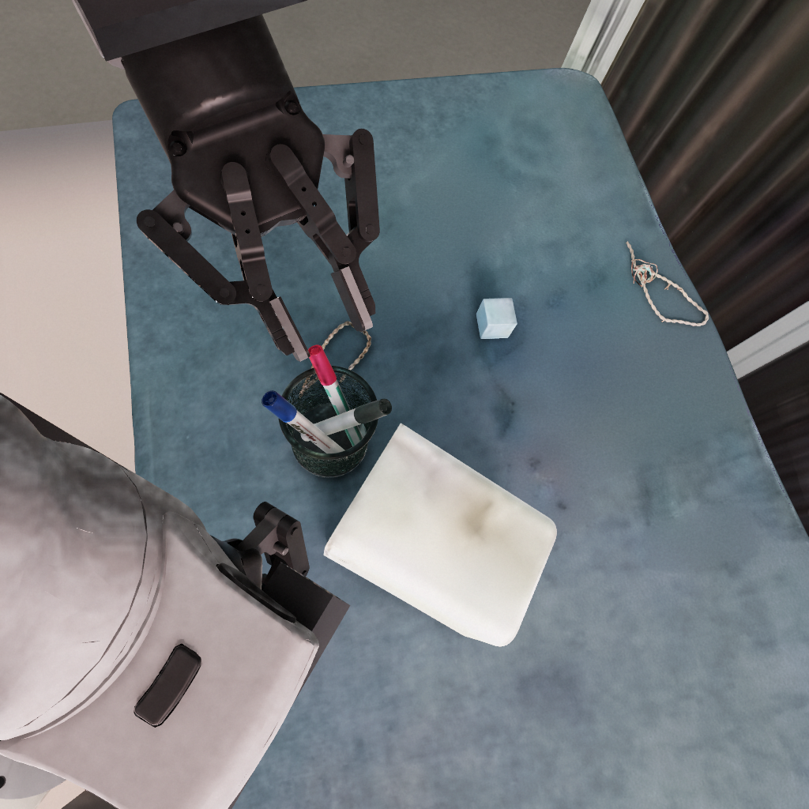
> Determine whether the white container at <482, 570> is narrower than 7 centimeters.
nope
